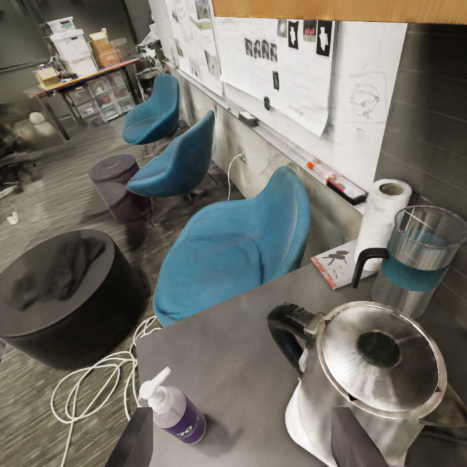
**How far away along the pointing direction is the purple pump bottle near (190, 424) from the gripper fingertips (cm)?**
25 cm

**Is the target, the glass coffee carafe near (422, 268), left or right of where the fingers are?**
right

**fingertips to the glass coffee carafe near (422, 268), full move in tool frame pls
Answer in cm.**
right: 29 cm, up: 2 cm, forward: 29 cm

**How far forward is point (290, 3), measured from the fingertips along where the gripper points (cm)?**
5 cm

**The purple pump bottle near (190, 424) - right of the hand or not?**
no

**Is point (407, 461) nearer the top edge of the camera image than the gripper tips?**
no

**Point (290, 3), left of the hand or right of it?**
right

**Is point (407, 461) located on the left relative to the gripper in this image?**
no

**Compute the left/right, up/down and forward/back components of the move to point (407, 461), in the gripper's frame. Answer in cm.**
right: 24 cm, down: 25 cm, forward: 25 cm

